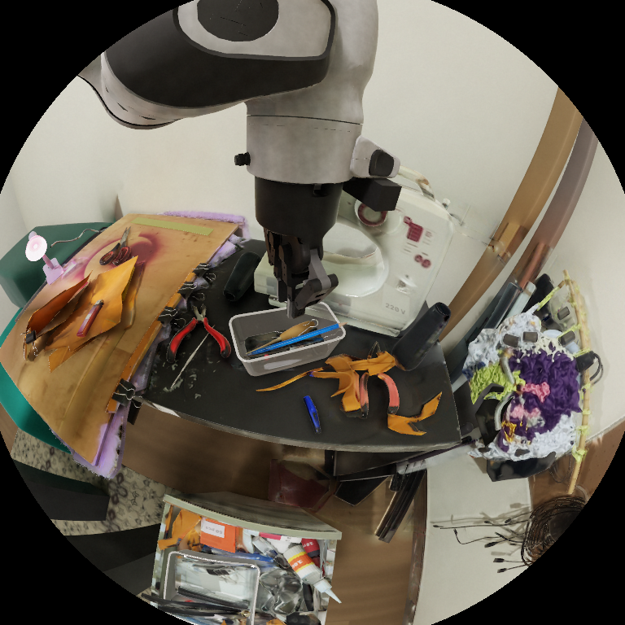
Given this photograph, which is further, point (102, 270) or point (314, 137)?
point (102, 270)

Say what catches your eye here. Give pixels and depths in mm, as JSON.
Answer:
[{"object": "orange fabric scraps", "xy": [342, 365], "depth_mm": 343}, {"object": "orange fabric sheet", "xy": [111, 281], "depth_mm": 345}]

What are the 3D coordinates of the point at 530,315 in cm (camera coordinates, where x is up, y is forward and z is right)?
(-0.6, 34.3, 47.4)

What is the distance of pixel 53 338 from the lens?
0.751ft

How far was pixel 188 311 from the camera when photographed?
37.5cm

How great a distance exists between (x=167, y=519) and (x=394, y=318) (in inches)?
21.00

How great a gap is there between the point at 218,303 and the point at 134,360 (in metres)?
0.184

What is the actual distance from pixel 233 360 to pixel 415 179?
375mm

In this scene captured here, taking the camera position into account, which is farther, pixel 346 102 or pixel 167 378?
pixel 167 378

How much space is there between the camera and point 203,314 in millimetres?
367

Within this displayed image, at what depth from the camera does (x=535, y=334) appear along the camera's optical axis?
0.315 meters

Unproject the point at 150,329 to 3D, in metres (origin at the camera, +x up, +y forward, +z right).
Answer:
(-0.027, 0.304, -0.257)

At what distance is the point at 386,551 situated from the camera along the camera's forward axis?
588 mm

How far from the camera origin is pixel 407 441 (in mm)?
281

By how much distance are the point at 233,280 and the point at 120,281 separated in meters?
0.235

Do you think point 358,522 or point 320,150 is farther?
point 358,522

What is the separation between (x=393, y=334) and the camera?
1.340 ft

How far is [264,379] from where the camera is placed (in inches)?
12.53
